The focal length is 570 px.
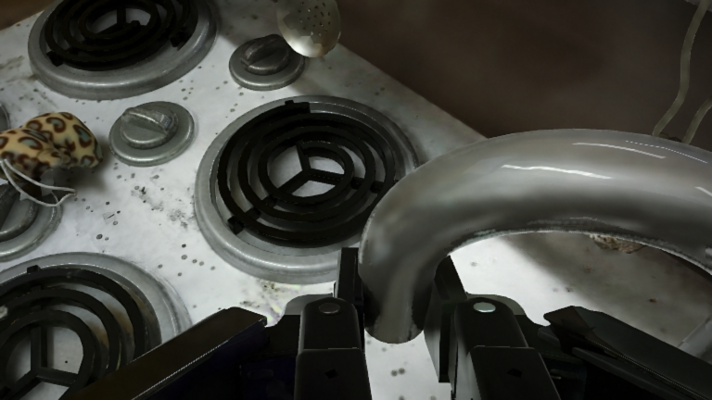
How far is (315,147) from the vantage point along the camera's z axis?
0.34m

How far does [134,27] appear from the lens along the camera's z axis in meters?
0.41

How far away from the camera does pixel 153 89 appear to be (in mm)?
392

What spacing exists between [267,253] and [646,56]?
202 millimetres

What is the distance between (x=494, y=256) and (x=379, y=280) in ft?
0.63

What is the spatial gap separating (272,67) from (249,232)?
0.13 meters

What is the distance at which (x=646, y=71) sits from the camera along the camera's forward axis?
0.832 feet

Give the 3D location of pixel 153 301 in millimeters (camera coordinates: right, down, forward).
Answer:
(-101, 50, 284)

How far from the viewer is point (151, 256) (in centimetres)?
31.3

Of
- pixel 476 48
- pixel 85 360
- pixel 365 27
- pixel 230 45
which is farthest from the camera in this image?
pixel 230 45

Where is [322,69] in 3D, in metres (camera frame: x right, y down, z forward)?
(-0.024, -0.091, 0.402)

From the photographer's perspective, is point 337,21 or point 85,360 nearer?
point 85,360

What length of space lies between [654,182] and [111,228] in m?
0.30

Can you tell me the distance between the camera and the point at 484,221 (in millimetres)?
106

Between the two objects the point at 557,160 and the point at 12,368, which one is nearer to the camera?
the point at 557,160

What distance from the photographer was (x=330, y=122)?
35.1 cm

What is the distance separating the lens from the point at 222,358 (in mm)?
105
